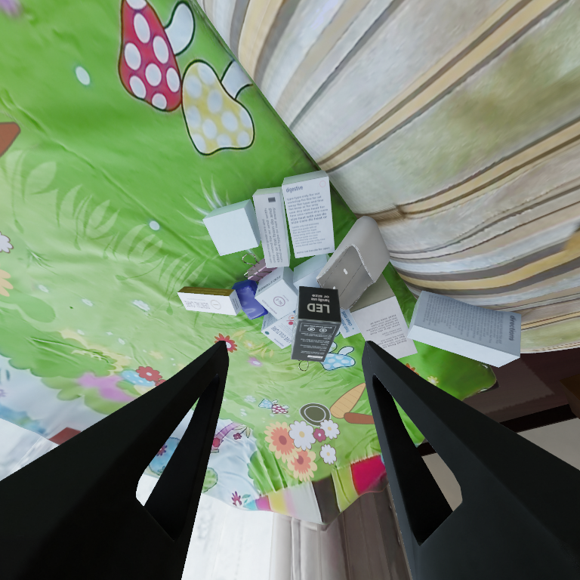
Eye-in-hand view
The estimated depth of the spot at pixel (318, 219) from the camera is 19.6cm.
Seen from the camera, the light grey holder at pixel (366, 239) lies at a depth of 20.4cm.
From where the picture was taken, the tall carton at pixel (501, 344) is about 19.5cm away.
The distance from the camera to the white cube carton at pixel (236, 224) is 20.9cm.
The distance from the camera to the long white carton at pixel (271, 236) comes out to 22.1cm.
